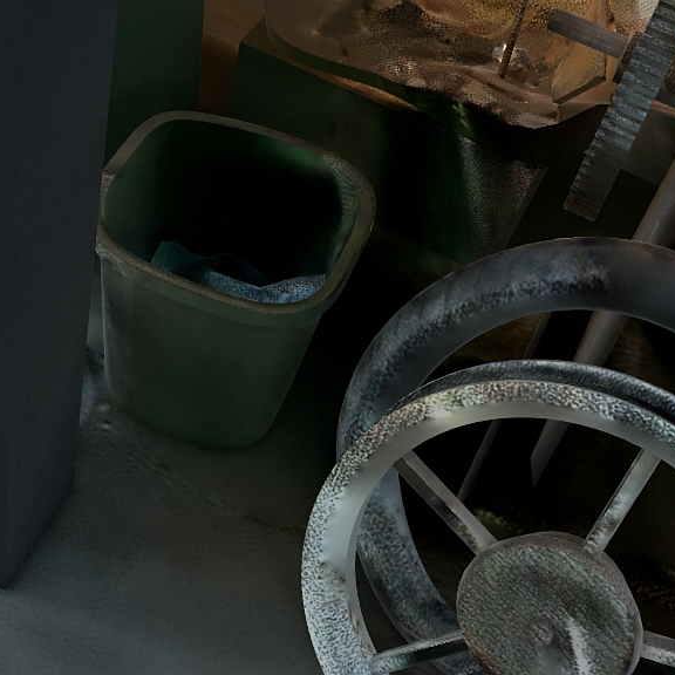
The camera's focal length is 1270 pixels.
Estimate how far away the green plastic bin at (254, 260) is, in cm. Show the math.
Physical size ≈ 34.3 cm
Edges: (130, 415), (273, 130)
Size in the image = sqrt((273 - 130)^2 + (415 - 130)^2) = 319 px
Depth = focal length * physical size / size in the image = 1270 * 34.3 / 319 = 136.6 cm
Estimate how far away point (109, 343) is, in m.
1.33
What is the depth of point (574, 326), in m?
1.47
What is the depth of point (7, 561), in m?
1.19
